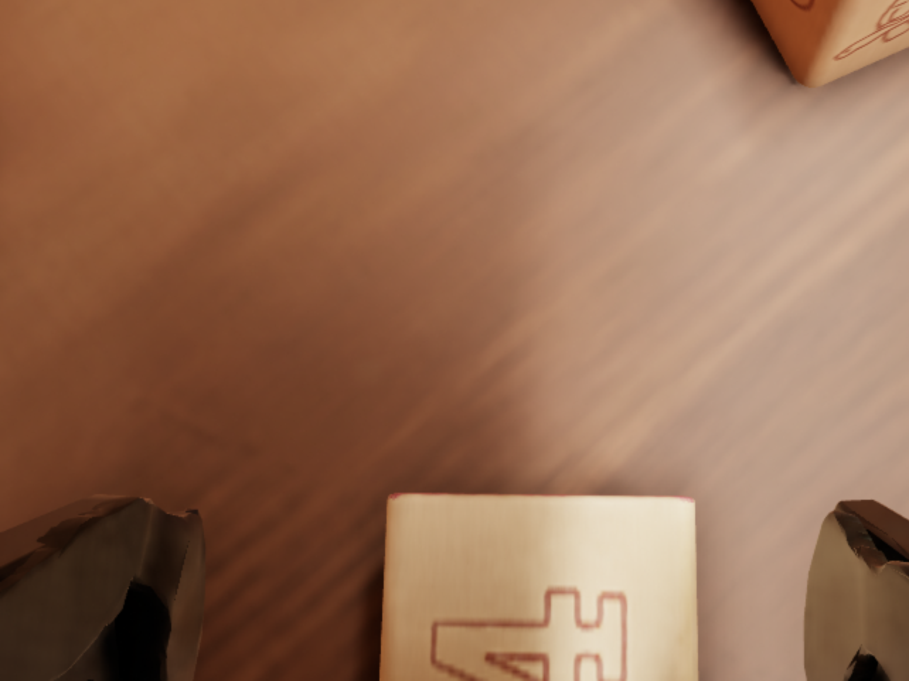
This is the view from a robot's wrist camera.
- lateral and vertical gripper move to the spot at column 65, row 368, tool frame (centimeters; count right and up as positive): [-6, -1]
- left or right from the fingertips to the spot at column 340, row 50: left
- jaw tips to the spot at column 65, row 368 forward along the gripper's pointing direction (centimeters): 5
